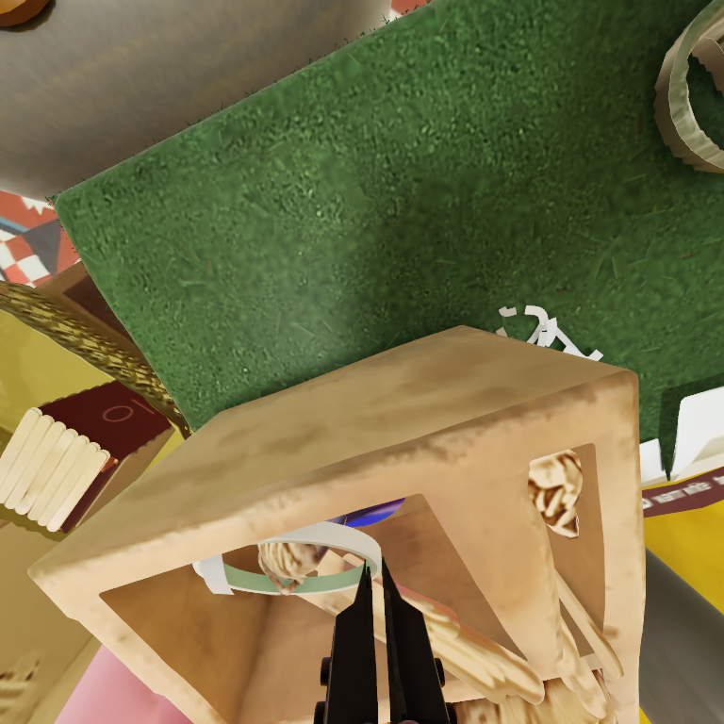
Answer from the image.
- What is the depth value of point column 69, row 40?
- 13.5 centimeters or so.
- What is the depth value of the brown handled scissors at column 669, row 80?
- 12.1 centimeters or so.
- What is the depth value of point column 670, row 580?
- 11.9 centimeters or so.
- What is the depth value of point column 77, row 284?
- 22.7 centimeters or so.
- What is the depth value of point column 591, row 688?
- 8.5 centimeters or so.
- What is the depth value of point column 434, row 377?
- 9.8 centimeters or so.
